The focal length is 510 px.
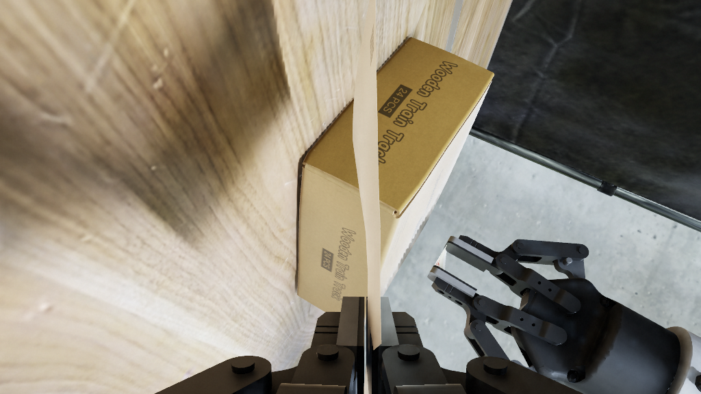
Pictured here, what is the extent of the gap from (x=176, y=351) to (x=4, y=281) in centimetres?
15.6

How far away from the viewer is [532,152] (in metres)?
1.142

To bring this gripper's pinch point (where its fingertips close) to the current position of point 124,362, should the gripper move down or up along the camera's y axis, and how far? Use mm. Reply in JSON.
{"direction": "down", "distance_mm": 36}

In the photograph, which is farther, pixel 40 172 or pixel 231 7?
pixel 231 7

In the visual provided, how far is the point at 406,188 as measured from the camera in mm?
297

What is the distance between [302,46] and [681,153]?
904mm

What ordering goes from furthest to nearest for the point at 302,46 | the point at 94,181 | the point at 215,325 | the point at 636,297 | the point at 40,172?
the point at 636,297 > the point at 215,325 > the point at 302,46 > the point at 94,181 > the point at 40,172

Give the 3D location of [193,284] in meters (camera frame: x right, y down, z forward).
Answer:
(-0.081, 0.045, 0.260)

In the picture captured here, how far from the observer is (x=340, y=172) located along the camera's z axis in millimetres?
298

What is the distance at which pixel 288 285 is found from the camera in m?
0.437

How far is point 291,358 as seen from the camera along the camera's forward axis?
0.639 m

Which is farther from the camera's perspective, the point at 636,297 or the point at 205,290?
the point at 636,297

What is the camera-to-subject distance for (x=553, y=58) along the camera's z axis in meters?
0.861

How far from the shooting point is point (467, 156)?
123.8cm

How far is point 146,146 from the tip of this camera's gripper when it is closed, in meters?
0.095

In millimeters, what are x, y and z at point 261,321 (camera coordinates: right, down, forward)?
(-73, 103, 419)

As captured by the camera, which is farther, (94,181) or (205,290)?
(205,290)

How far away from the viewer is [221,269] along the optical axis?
0.930 ft

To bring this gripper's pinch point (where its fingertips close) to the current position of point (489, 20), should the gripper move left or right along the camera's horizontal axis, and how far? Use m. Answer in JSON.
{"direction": "right", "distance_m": 0.180}

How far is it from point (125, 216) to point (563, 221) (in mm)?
1149

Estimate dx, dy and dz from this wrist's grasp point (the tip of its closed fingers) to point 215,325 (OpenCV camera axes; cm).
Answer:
(-9.0, 4.0, 16.9)

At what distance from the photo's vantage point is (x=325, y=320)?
0.147 metres

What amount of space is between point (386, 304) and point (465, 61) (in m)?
0.258

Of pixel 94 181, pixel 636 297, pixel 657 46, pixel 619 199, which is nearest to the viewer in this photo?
pixel 94 181

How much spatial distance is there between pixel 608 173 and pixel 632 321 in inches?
31.63

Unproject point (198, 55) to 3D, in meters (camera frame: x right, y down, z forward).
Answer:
(-0.051, -0.047, 0.170)

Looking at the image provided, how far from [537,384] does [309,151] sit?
223 mm
